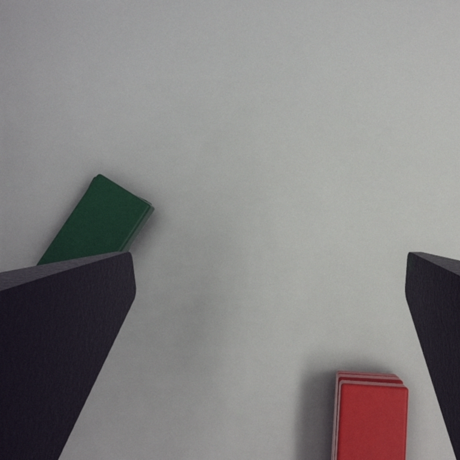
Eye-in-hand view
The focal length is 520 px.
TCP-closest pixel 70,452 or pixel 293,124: Pixel 293,124.
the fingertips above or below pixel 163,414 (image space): Above.
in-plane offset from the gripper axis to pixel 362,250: 2.8 cm right, 2.6 cm down.
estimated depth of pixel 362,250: 18.8 cm.
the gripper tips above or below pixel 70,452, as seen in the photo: Above.
